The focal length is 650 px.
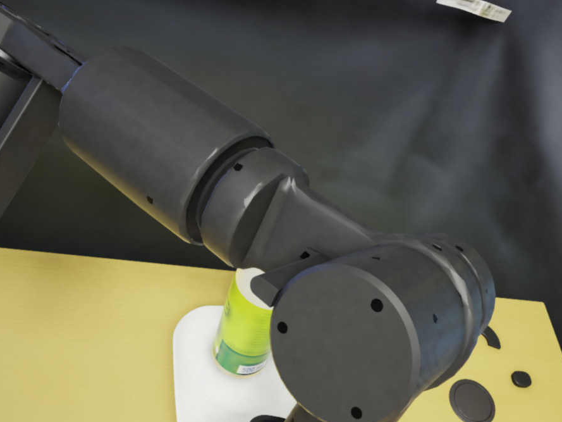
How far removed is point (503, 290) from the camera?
1.022 m

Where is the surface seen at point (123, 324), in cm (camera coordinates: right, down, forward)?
(-16.8, 12.1, 69.5)

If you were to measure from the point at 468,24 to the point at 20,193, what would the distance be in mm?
920

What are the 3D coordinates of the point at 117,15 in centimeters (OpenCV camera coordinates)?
(-25.3, -30.3, 102.1)

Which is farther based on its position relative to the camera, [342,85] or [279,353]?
[342,85]

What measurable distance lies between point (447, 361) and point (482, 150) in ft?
2.709

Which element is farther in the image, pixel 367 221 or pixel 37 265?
pixel 367 221

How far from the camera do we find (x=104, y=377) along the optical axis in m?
0.653

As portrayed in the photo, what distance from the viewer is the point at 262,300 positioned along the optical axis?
241 millimetres

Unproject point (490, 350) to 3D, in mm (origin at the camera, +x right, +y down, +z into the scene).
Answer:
(260, 174, 801)

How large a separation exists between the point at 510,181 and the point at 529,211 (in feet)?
0.201

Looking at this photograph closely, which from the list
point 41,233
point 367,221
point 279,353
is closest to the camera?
point 279,353

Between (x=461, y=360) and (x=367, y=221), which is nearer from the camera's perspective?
(x=461, y=360)

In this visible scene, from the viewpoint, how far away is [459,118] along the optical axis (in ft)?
3.356

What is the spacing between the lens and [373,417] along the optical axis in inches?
8.67

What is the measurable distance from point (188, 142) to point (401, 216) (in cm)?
97.4

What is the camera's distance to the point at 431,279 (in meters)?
0.240

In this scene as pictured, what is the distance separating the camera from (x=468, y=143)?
3.374 feet

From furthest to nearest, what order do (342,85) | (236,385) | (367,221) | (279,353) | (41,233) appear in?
1. (41,233)
2. (367,221)
3. (342,85)
4. (236,385)
5. (279,353)

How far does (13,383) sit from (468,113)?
0.739 m

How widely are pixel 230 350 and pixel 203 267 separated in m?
0.866

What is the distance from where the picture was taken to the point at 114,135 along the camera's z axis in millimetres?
306

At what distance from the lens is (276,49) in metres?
1.019
